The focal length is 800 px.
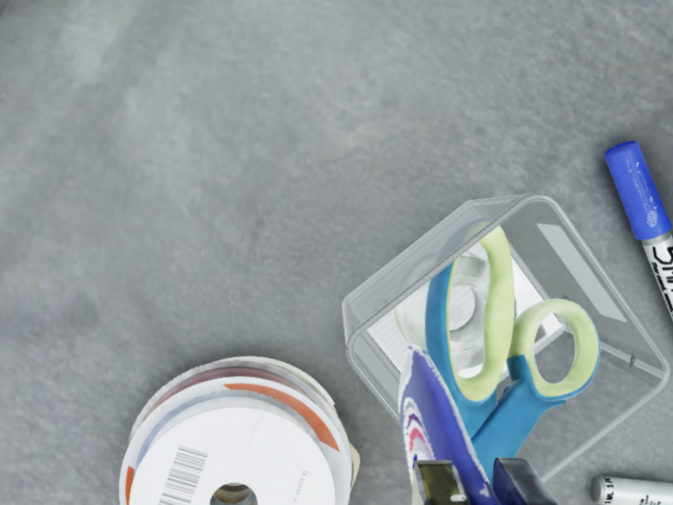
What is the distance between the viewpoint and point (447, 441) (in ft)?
0.60

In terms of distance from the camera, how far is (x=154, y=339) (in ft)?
1.21

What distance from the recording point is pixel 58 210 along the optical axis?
35.8 cm

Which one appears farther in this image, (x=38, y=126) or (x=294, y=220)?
(x=294, y=220)

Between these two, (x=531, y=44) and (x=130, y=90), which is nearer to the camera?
(x=130, y=90)

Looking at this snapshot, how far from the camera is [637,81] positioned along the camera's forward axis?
0.39 meters

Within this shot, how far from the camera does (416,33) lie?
1.206 ft

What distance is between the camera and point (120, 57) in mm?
345

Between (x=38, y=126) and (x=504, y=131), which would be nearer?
(x=38, y=126)

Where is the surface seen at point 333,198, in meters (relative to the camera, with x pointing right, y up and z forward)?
(-0.001, 0.025, 0.374)

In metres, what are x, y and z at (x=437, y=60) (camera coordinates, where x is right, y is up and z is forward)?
(0.046, 0.088, 0.371)

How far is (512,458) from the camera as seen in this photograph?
16.3 centimetres

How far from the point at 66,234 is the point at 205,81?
9.4 centimetres

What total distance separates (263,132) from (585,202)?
16.0cm

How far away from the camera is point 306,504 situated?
12.85 inches

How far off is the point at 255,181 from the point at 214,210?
0.02 meters

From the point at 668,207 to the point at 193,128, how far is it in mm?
233
